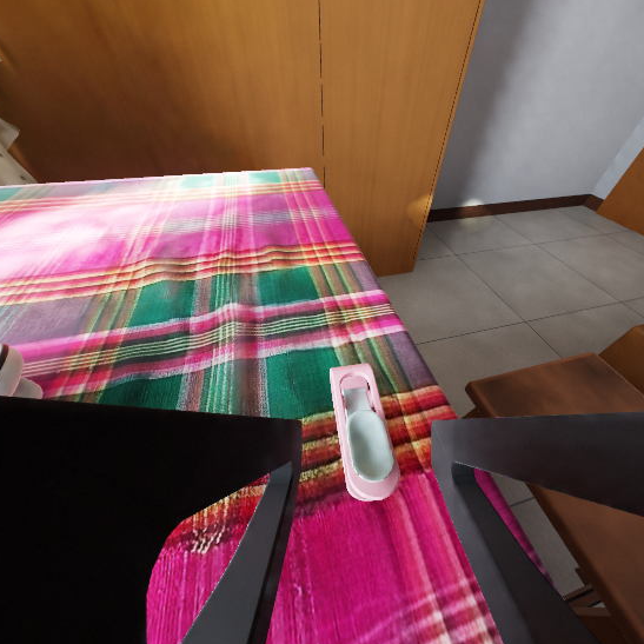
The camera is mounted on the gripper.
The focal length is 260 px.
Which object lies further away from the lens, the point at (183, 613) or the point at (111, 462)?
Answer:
the point at (183, 613)
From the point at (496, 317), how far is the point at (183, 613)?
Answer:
around 55.5 inches
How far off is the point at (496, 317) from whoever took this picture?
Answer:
around 45.7 inches
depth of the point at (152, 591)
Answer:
around 3.2 inches
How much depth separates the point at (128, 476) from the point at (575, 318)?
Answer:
around 43.7 inches
